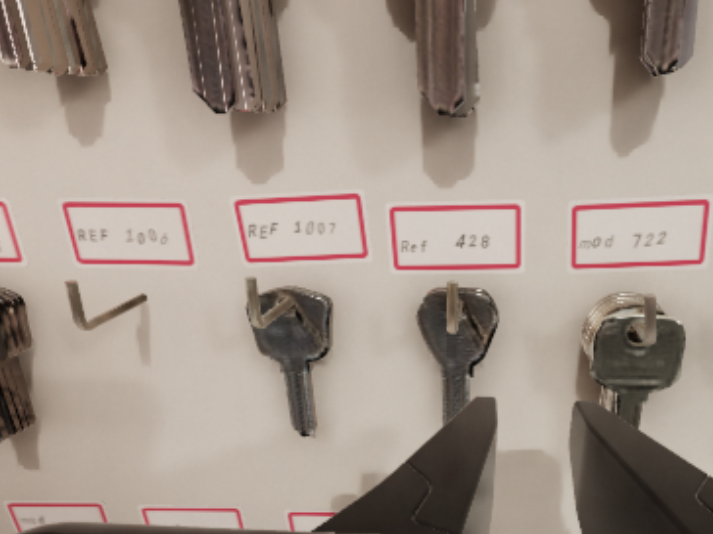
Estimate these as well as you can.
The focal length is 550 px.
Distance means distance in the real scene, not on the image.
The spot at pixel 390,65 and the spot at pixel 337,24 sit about 0.015m from each other.
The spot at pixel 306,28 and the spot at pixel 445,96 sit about 0.045m from each other.
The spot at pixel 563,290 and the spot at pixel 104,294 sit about 0.131m from each other.
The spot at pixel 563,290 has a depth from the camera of 0.142m.
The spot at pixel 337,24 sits 0.144m from the camera.
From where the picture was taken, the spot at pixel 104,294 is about 0.180m away.
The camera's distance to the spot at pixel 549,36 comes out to 0.131m.
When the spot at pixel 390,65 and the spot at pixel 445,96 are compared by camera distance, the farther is the spot at pixel 390,65.
